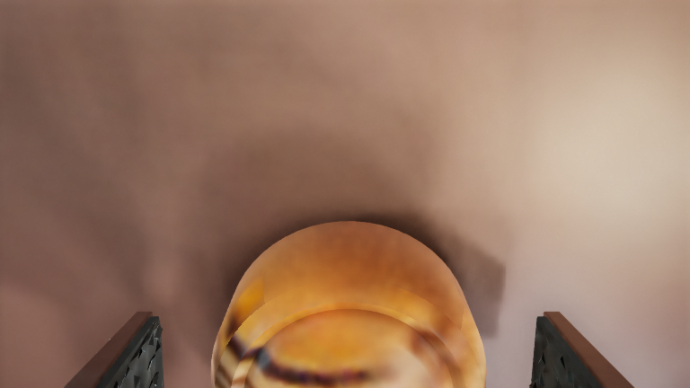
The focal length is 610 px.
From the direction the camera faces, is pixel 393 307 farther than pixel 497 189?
No

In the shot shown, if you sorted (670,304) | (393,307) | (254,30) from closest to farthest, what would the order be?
(393,307), (254,30), (670,304)

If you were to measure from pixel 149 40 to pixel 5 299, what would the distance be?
8.7 centimetres

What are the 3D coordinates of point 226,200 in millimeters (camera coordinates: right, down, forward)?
(-32, 2, 165)

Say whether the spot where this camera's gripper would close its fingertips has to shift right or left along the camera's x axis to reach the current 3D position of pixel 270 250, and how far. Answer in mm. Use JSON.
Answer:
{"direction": "left", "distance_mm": 20}

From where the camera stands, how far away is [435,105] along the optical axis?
6.19 inches

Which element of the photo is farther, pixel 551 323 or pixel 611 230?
pixel 611 230

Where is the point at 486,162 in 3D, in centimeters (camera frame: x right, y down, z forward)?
(3.8, -0.9, 16.2)

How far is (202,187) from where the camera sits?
16.4 centimetres

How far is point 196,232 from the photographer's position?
0.552 ft

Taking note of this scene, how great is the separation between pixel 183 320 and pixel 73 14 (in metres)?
0.09

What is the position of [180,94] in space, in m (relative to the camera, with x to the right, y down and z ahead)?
(-0.043, -0.026, 0.157)

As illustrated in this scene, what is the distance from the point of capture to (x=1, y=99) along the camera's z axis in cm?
15.8

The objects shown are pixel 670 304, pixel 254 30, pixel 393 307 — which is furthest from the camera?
pixel 670 304

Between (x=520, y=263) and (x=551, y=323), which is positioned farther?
(x=520, y=263)

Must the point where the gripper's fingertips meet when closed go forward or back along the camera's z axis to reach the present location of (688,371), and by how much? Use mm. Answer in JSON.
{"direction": "forward", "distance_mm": 25}

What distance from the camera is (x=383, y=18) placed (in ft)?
0.50

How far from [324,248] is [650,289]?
97mm

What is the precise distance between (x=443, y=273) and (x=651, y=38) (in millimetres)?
79

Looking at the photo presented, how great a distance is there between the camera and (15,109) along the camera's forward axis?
158 millimetres

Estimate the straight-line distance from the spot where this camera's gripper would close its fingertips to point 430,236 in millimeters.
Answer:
40

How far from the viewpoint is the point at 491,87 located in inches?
6.14

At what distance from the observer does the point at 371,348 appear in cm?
13.2

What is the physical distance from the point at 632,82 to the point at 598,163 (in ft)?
0.07

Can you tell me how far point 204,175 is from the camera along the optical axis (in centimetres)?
16.3

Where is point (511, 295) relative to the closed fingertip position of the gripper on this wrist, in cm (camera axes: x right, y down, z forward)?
(4.7, -1.2, 1.8)

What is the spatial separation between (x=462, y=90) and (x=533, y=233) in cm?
4.5
